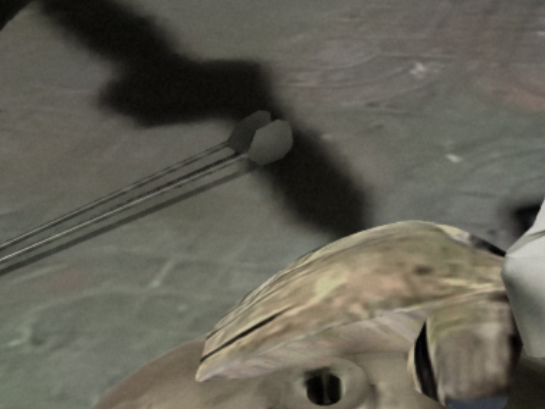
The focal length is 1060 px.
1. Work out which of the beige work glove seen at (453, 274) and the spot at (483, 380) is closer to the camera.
The spot at (483, 380) is closer to the camera.
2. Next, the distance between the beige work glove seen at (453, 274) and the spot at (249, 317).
It comes to 10 cm.
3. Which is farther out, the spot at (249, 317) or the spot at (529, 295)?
The spot at (249, 317).
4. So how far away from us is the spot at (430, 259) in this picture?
Close to 50 cm.
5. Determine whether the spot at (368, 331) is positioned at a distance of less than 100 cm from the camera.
Yes
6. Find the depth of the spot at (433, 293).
The depth is 48 cm.
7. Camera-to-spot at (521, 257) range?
Maybe 23 cm.
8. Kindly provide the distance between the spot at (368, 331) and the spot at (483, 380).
Around 7 cm, point to point.
